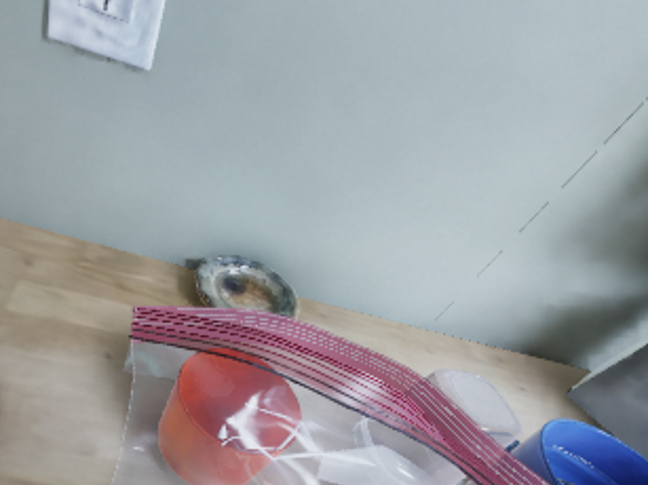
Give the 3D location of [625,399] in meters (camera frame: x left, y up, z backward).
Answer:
(-0.267, -0.162, -0.492)

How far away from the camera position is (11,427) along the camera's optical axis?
7.13 inches

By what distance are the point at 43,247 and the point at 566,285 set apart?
0.51 m

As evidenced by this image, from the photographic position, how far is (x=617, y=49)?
1.297 feet

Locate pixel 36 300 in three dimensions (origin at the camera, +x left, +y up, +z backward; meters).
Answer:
(0.205, -0.039, -0.260)

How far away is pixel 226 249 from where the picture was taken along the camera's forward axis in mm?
394

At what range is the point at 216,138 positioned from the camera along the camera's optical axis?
1.112ft

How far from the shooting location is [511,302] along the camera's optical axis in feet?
1.72

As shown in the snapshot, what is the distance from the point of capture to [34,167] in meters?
0.30

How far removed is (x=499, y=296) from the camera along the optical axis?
20.24 inches

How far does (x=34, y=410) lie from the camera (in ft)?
0.64

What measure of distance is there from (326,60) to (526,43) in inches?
5.15

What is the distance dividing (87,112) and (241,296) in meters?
0.19

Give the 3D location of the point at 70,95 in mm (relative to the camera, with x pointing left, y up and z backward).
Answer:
(181, 102, -291)

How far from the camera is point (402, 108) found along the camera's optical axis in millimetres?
371
